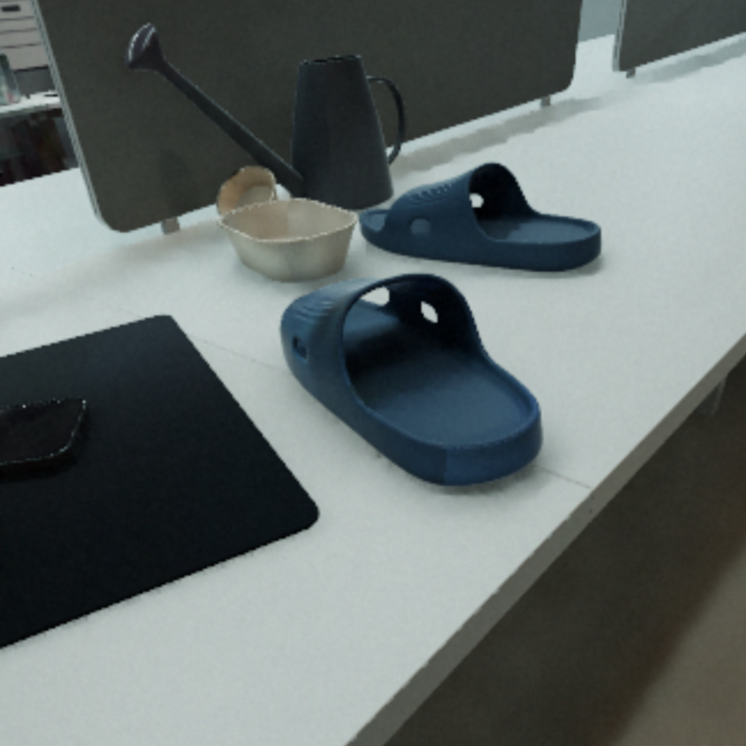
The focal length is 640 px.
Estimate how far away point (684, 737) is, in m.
0.984
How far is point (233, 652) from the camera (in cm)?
27.9
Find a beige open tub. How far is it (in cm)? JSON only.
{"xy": [277, 245], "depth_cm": 61.7}
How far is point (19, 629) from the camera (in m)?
0.300
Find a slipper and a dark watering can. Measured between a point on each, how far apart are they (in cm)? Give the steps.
Slipper: pixel (509, 219), depth ~ 68.2 cm
Dark watering can: pixel (339, 169), depth ~ 83.1 cm
Gap across the image ~ 21.8 cm
Depth gap = 83.1 - 68.2 = 14.9 cm
Straight-line distance = sqrt(gap across the image**2 + depth gap**2) = sqrt(21.8**2 + 14.9**2) = 26.4 cm
